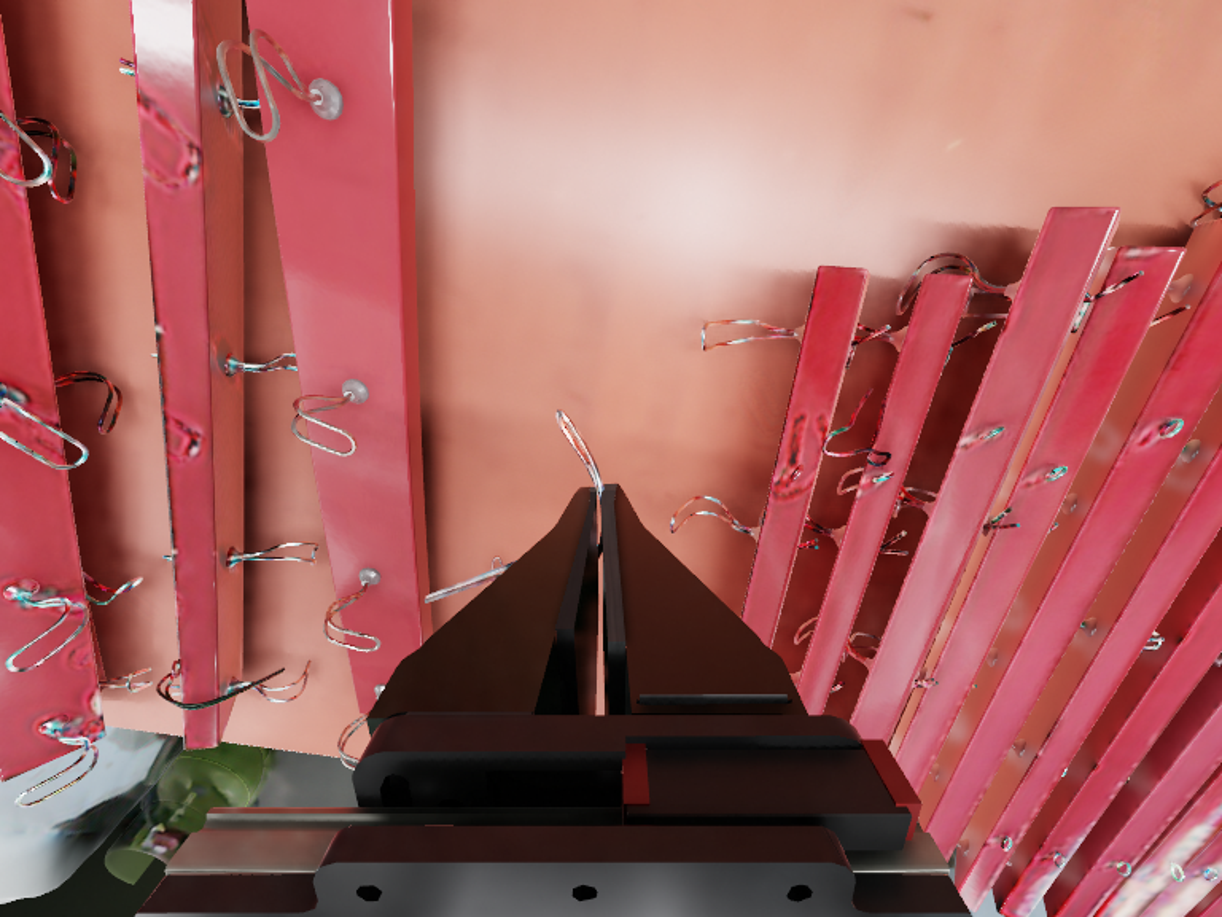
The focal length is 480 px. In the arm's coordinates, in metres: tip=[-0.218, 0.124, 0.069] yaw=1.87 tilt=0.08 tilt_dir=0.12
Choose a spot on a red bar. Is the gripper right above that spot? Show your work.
Red bar: pixel (328, 50)
Where the gripper would land: (608, 422)
Gap right in the picture ≈ -0.080 m
Gap up in the picture ≈ 0.127 m
Picture right, in the arm's axes = (cos(yaw), sin(yaw)) = (cos(1.87), sin(1.87)) = (-0.295, 0.956)
Picture up, in the arm's axes = (-sin(yaw), cos(yaw)) = (-0.956, -0.295)
Move = gap right × picture right + gap up × picture up = -0.080 × (-0.295, 0.956) + 0.127 × (-0.956, -0.295) = (-0.098, -0.114) m
Target = tip + move = (-0.218, 0.124) + (-0.098, -0.114) = (-0.316, 0.010) m
Length of the move = √((-0.098)² + (-0.114)²) = 0.150 m
Lined up (within 0.02 m)? 0.150 ≥ 0.02, so no
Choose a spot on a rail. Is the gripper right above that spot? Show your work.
Rail: pixel (1041, 333)
Where the gripper would land: (608, 422)
Gap right in the picture ≈ 0.139 m
Gap up in the picture ≈ 0.049 m
Picture right, in the arm's axes = (cos(yaw), sin(yaw)) = (cos(1.87), sin(1.87)) = (-0.295, 0.956)
Picture up, in the arm's axes = (-sin(yaw), cos(yaw)) = (-0.956, -0.295)
Move = gap right × picture right + gap up × picture up = 0.139 × (-0.295, 0.956) + 0.049 × (-0.956, -0.295) = (-0.088, 0.118) m
Target = tip + move = (-0.218, 0.124) + (-0.088, 0.118) = (-0.306, 0.242) m
Length of the move = √((-0.088)² + 0.118²) = 0.147 m
Lined up (within 0.02 m)? 0.147 ≥ 0.02, so no
